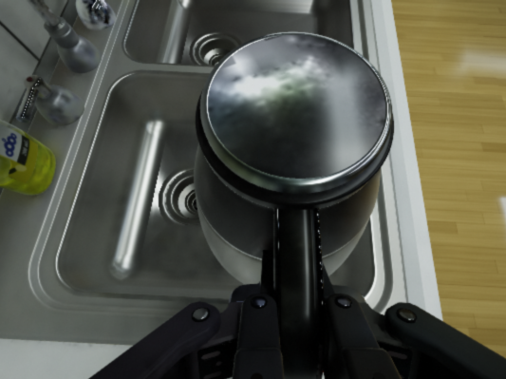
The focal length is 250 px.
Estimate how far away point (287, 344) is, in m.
0.089
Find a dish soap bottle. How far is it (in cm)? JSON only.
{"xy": [32, 161], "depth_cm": 32.3}
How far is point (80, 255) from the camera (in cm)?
36.9
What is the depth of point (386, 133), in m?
0.096
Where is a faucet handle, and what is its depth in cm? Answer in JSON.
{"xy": [45, 92], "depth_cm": 35.0}
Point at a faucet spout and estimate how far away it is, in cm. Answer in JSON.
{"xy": [45, 13], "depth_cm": 35.0}
